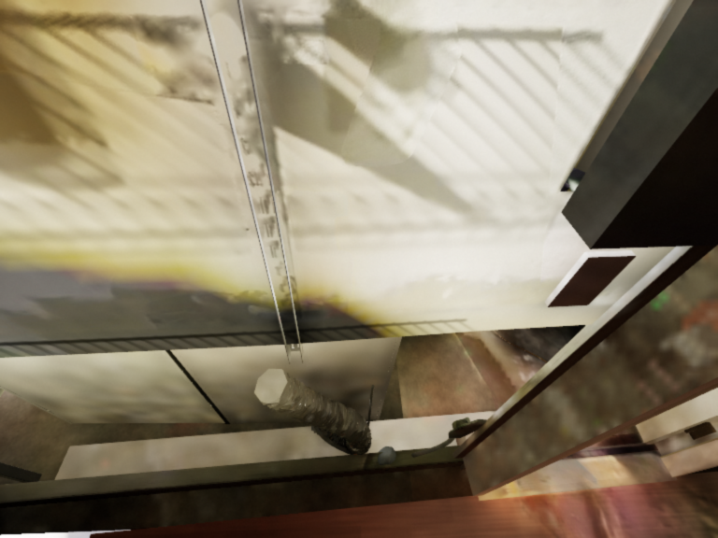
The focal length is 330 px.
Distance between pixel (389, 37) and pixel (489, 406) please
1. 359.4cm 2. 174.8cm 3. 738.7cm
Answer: 2. 174.8cm
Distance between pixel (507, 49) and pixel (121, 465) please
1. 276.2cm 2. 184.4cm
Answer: 2. 184.4cm
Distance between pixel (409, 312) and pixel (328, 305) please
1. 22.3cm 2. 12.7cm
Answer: 2. 12.7cm
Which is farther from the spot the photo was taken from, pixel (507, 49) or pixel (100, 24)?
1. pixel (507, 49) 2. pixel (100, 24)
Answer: 1. pixel (507, 49)
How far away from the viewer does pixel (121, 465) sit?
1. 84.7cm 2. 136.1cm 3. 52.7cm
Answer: 2. 136.1cm
